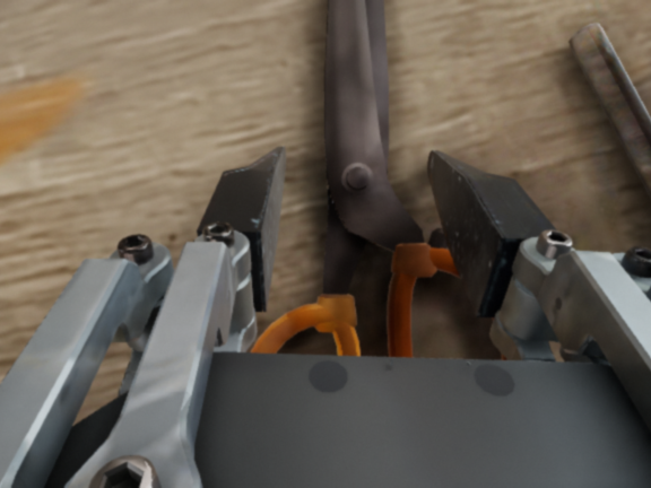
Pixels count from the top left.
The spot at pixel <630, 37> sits 9.7 centimeters from the gripper's fingertips.
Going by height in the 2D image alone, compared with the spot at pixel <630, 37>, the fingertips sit lower.
